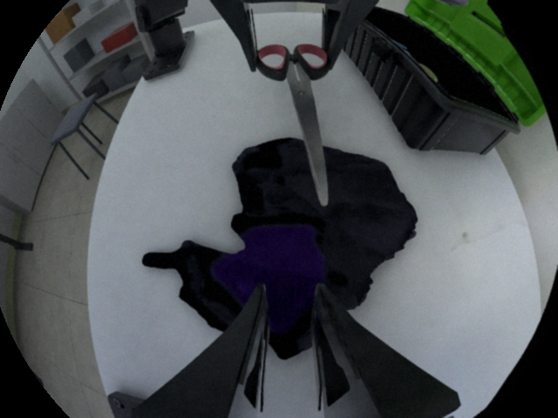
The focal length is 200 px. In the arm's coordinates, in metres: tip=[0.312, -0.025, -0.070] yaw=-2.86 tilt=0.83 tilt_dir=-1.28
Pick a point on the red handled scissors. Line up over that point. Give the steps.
Red handled scissors: pixel (307, 124)
Where the gripper would land: (287, 293)
Gap right in the picture ≈ 0.011 m
Gap up in the picture ≈ 0.091 m
Picture right, in the arm's axes = (cos(yaw), sin(yaw)) = (cos(-2.86), sin(-2.86)) = (-0.961, -0.278)
Picture up, in the arm's axes = (-sin(yaw), cos(yaw)) = (0.278, -0.961)
Move = gap right · picture right + gap up · picture up = 0.011 · (-0.961, -0.278) + 0.091 · (0.278, -0.961) = (0.015, -0.091) m
Target = tip + move = (0.312, -0.025) + (0.015, -0.091) = (0.327, -0.116) m
Distance to move = √(0.015² + (-0.091)²) = 0.092 m
Lined up to begin with (within 0.02 m)? 0.092 ≥ 0.02, so no
